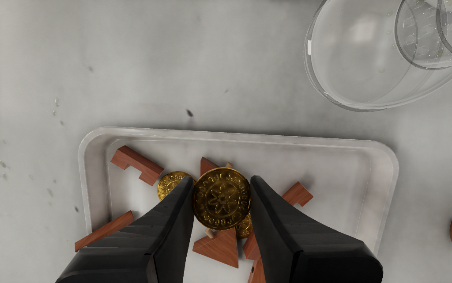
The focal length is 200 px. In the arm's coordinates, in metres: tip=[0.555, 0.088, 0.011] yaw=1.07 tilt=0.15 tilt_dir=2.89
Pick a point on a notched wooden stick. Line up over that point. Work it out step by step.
Notched wooden stick: at (301, 193)
Going straight down, the gripper lands at: (223, 166)
Offset right in the image ~ 0.060 m
Offset up in the image ~ -0.018 m
Image right, in the arm's axes = (cos(yaw), sin(yaw)) = (cos(1.07), sin(1.07)) = (0.480, 0.877)
Image up, in the arm's axes = (-sin(yaw), cos(yaw)) = (-0.877, 0.480)
Move = offset right * image right + offset up * image up = 0.060 * (0.480, 0.877) + (-0.018) * (-0.877, 0.480) = (0.045, 0.044) m
Goal = tip + move = (0.555, 0.088) + (0.045, 0.044) = (0.600, 0.132) m
Distance to move = sqrt(0.045**2 + 0.044**2) = 0.063 m
Lined up before moving (within 0.02 m)? 0.063 >= 0.02, so no
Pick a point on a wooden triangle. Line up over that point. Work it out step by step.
Wooden triangle: at (221, 242)
Going straight down, the gripper lands at: (223, 166)
Offset right in the image ~ -0.001 m
Offset up in the image ~ -0.062 m
Image right, in the arm's axes = (cos(yaw), sin(yaw)) = (cos(1.07), sin(1.07)) = (0.480, 0.877)
Image up, in the arm's axes = (-sin(yaw), cos(yaw)) = (-0.877, 0.480)
Move = offset right * image right + offset up * image up = -0.001 * (0.480, 0.877) + (-0.062) * (-0.877, 0.480) = (0.054, -0.031) m
Goal = tip + move = (0.555, 0.088) + (0.054, -0.031) = (0.609, 0.057) m
Distance to move = sqrt(0.054**2 + (-0.031)**2) = 0.062 m
Lined up before moving (within 0.02 m)? 0.062 >= 0.02, so no
